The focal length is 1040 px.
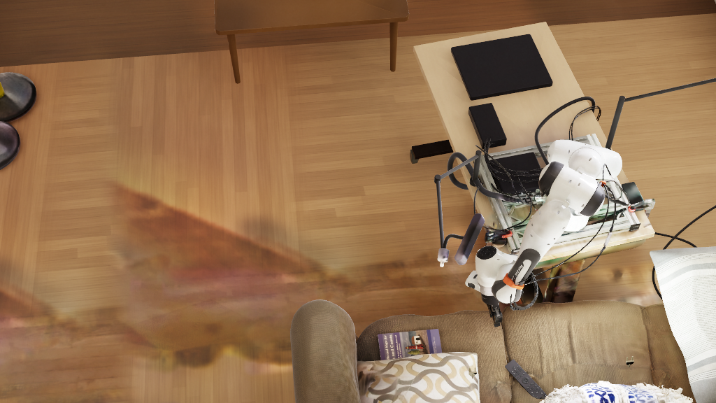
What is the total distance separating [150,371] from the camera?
14.382 feet

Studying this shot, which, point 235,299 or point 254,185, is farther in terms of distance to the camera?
point 254,185

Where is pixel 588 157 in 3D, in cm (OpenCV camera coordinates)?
(73.7, -14.2, 332.3)

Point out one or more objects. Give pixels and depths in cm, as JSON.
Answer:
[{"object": "dark gray remote", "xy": [517, 373], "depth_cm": 383.3}]

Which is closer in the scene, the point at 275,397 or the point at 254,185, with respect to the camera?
the point at 275,397

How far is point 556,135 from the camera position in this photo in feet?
13.729

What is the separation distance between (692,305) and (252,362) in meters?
1.801

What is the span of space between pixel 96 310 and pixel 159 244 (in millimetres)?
423

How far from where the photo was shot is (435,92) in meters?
4.327

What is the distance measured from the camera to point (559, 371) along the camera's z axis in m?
3.838

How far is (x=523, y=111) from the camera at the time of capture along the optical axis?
4.261m

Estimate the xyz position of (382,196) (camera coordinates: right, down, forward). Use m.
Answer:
(0.118, -0.022, 4.927)

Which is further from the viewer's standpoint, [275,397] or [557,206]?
[275,397]

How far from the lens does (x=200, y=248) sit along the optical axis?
4.759 meters

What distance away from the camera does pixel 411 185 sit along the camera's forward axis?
4.969 meters

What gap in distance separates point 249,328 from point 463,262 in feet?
4.995

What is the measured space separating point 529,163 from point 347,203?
1140 millimetres

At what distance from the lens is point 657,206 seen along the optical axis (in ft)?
15.999
